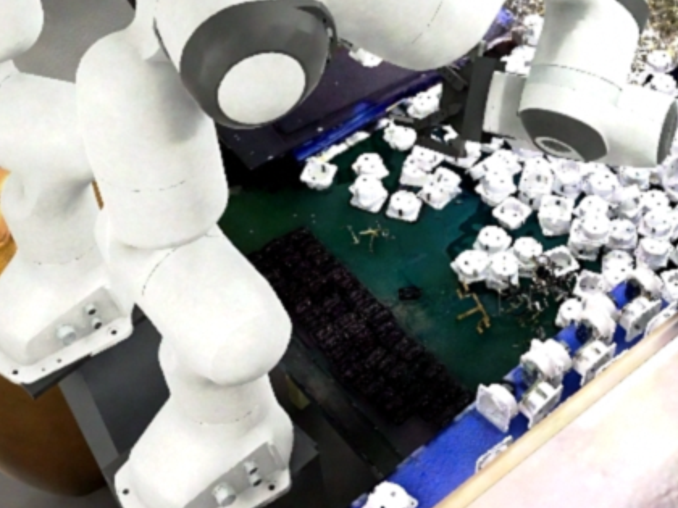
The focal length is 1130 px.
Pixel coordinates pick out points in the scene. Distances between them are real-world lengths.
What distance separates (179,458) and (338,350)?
36.0cm

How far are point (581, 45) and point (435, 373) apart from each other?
600mm

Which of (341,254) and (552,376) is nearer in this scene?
(552,376)

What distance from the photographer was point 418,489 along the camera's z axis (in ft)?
3.829

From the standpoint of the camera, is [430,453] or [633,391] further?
[430,453]

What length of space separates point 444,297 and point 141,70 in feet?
2.743

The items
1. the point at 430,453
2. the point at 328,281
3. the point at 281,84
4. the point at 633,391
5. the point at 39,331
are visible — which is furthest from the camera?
the point at 328,281

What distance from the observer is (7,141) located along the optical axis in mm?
1238

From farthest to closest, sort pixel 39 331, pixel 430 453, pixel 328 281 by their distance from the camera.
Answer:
pixel 328 281 → pixel 39 331 → pixel 430 453

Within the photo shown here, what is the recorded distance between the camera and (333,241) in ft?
5.632

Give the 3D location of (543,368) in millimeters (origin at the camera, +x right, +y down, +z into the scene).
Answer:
(218, 122, 1195)

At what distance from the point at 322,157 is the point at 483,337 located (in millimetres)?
427

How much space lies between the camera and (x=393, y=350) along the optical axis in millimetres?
1571

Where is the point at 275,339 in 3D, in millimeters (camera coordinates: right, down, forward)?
(-60, 80, 1061)

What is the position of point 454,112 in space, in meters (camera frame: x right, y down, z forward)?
(0.131, -0.161, 1.279)

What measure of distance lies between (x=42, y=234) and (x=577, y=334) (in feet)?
2.093

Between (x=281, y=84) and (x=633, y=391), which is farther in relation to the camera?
(x=633, y=391)

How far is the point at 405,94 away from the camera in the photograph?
1859mm

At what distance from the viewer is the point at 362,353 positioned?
5.154ft

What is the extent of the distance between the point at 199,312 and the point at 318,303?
588 mm

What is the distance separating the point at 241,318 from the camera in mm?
1042

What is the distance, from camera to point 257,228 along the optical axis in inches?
68.59

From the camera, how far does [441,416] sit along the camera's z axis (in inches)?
59.09
